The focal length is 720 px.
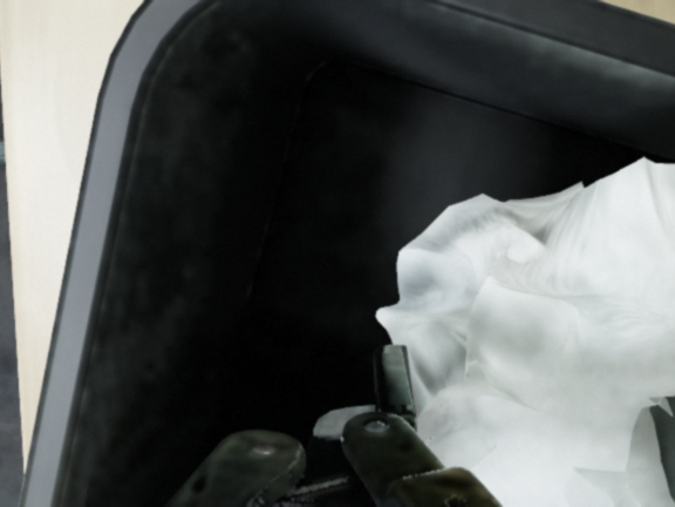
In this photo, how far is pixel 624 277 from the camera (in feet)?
0.419

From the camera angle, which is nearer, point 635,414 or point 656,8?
point 635,414

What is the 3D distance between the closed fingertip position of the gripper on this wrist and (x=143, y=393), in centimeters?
9.0

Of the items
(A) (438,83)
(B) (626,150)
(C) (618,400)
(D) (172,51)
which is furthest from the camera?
(B) (626,150)

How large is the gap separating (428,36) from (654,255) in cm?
6.7

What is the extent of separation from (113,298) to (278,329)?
0.164 m

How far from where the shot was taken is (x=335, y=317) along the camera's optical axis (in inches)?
11.37

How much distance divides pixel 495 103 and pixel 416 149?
0.111ft

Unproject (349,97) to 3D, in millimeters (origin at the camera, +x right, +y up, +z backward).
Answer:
(5, 58, -267)

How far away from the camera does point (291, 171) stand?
276mm

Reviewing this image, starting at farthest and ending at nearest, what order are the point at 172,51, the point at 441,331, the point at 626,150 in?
the point at 626,150 > the point at 441,331 > the point at 172,51

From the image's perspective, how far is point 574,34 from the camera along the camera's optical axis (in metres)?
0.109

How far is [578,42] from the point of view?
10.9 centimetres

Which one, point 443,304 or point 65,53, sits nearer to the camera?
point 443,304

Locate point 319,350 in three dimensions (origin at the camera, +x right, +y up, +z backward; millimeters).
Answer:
(-7, -39, -292)

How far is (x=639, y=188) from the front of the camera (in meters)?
0.124

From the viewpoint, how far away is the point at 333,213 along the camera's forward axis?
278mm

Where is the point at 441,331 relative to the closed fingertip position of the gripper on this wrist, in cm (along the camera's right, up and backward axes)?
(-1.8, 1.1, 0.6)

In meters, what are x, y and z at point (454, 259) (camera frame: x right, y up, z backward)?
(0.025, -0.001, -0.155)

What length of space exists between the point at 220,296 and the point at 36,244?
0.104 m

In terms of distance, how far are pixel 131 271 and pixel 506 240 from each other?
75mm

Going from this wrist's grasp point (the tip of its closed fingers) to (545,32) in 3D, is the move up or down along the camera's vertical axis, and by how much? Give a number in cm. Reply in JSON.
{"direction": "up", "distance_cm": 6.3}

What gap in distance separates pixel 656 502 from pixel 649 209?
59 mm

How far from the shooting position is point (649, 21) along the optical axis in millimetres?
108

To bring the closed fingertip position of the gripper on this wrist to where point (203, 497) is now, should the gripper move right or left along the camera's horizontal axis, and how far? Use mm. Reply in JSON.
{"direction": "left", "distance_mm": 61}

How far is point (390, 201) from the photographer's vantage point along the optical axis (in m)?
0.276

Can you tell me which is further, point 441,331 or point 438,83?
point 438,83
